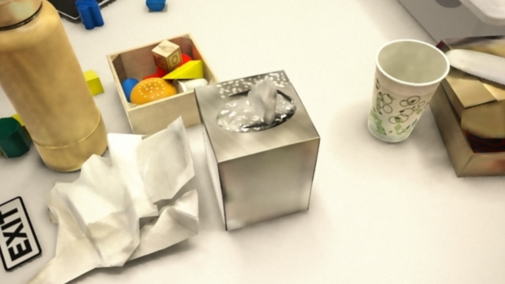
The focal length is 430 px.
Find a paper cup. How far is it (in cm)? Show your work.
Location: (398, 84)
Edges: (369, 130), (425, 42)
Span in the image = sqrt((425 - 369)^2 + (130 - 42)^2) = 104 px
Real span ≈ 13.1 cm
Depth = focal length * real span / span in the image = 430 * 13.1 / 104 = 54.2 cm
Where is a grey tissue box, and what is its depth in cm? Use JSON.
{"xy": [280, 150], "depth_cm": 42.5}
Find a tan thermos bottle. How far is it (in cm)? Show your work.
Location: (42, 99)
Edges: (10, 103), (79, 62)
Span in the image = sqrt((79 - 10)^2 + (103 - 62)^2) = 80 px
Real span ≈ 8.9 cm
Depth = focal length * real span / span in the image = 430 * 8.9 / 80 = 47.8 cm
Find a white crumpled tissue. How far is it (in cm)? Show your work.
Location: (126, 193)
Edges: (84, 162), (120, 266)
Span in the image = sqrt((120 - 84)^2 + (266 - 162)^2) = 110 px
Real span ≈ 13.3 cm
Depth = focal length * real span / span in the image = 430 * 13.3 / 110 = 52.0 cm
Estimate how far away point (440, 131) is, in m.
0.600
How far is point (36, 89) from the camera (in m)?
0.468
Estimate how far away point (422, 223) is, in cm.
51.5
